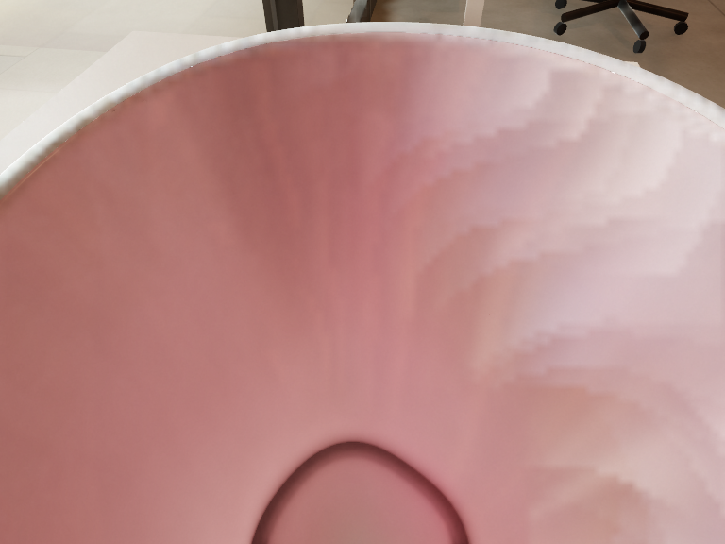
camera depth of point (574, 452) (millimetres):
79
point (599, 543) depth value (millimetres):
68
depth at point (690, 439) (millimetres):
54
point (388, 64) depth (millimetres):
71
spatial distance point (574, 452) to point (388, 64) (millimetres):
71
